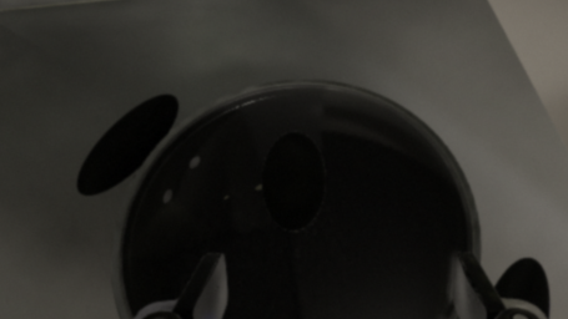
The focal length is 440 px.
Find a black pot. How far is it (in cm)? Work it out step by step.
Pixel: (114, 150)
Edges: (83, 195), (169, 94)
Apparent size = sqrt((169 - 83)**2 + (195 - 94)**2) = 133 px
Real size ~ 9.7 cm
Distance = focal length * real size / apparent size = 440 * 9.7 / 133 = 32.1 cm
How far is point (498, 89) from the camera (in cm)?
48.9
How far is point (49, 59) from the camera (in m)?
0.512
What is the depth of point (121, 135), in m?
0.322
